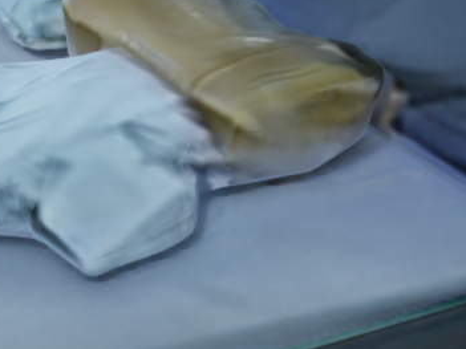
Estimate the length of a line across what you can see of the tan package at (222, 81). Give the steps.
Actual span ≈ 35.9 cm
Endpoints: (62, 6), (354, 143)
Span in pixels = √((354 − 62)² + (143 − 6)²) = 323 px
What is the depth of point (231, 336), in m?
0.49
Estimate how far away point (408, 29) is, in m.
0.77
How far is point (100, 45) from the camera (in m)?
0.79
